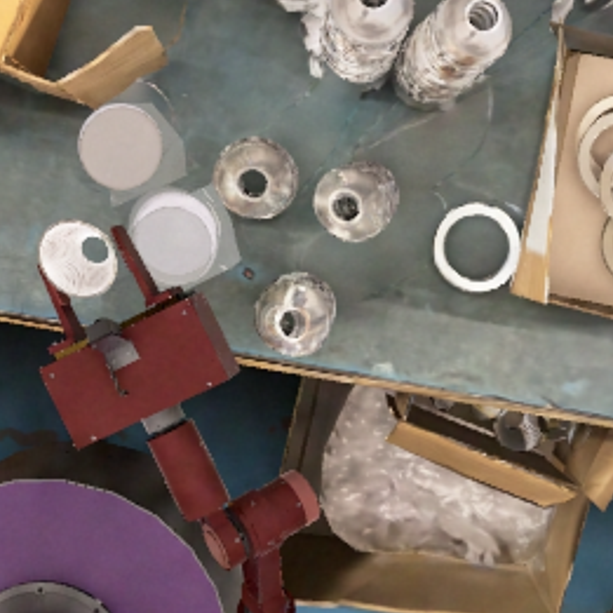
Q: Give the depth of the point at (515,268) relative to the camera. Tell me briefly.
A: Somewhere near 128 centimetres.
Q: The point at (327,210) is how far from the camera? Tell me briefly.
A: Looks like 116 centimetres.
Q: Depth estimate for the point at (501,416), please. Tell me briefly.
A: 166 centimetres from the camera.
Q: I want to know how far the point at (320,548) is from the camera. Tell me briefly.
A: Approximately 208 centimetres.
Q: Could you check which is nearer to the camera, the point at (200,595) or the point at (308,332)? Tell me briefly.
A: The point at (308,332), it seems.
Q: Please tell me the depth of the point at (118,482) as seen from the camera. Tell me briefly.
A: Depth: 189 centimetres.
